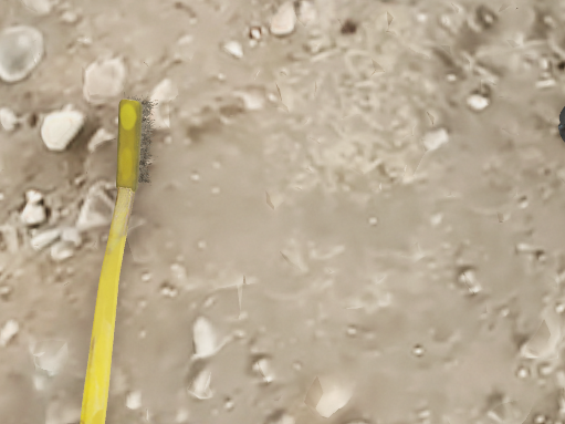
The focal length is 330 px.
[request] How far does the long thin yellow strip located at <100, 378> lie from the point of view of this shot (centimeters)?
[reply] 16.1cm
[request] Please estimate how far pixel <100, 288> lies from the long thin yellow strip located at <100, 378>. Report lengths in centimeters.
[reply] 4.7cm
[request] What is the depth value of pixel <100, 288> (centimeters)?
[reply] 15.6cm
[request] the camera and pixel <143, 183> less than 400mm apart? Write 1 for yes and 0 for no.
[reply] 1
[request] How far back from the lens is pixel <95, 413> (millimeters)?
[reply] 163mm
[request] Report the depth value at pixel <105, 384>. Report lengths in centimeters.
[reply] 16.2cm
